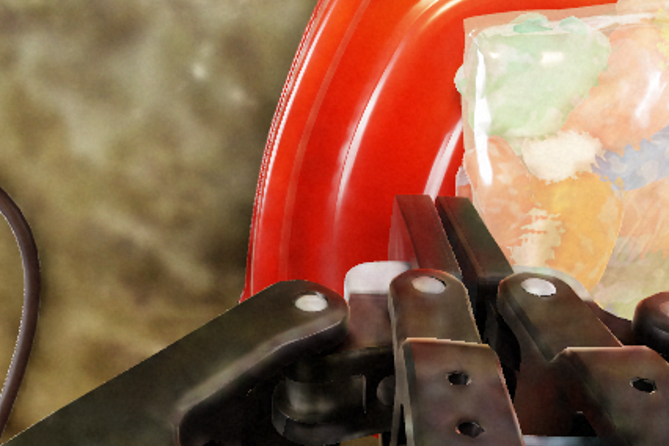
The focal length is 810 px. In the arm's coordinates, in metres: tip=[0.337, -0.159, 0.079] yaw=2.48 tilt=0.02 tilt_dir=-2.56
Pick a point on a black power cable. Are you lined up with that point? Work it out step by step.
Black power cable: at (2, 413)
Where the gripper would land: (395, 172)
Error right in the image ≈ -0.108 m
Error up in the image ≈ -0.076 m
Image right, in the arm's axes = (cos(yaw), sin(yaw)) = (cos(2.48), sin(2.48)) = (-0.789, 0.614)
Image up, in the arm's axes = (-sin(yaw), cos(yaw)) = (-0.614, -0.789)
Move = error right × image right + error up × image up = -0.108 × (-0.789, 0.614) + (-0.076) × (-0.614, -0.789) = (0.132, -0.006) m
Target = tip + move = (0.337, -0.159) + (0.132, -0.006) = (0.469, -0.165) m
Length of the move = √(0.132² + (-0.006)²) = 0.132 m
Lined up (within 0.02 m)? 0.132 ≥ 0.02, so no
